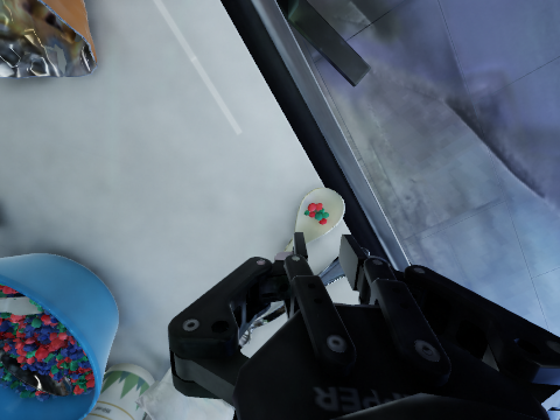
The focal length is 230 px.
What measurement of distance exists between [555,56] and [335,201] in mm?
1332

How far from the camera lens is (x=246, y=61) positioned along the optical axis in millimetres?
166

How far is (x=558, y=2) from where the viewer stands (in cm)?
85.6

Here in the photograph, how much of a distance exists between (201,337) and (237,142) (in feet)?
0.479

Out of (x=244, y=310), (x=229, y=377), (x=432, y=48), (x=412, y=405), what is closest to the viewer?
(x=412, y=405)

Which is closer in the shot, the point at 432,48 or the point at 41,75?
the point at 41,75

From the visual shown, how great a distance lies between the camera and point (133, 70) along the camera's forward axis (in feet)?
0.552

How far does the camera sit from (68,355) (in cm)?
19.4

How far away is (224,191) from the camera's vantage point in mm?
197

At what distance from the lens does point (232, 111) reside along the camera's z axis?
0.177 meters

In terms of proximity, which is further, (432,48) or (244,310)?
(432,48)

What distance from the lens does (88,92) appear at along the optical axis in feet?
0.568

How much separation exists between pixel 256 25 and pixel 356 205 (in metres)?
0.195

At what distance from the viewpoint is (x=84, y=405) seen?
20.2 centimetres

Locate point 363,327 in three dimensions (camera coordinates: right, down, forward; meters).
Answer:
(0.029, 0.042, 0.084)

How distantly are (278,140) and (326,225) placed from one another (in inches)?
3.16

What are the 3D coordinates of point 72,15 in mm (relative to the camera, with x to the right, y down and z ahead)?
(-128, -120, 138)

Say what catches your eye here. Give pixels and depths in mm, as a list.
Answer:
- serving spoon (64, 387): 216 mm
- pale yellow spoon (309, 228): 200 mm
- blue bowl (95, 301): 200 mm
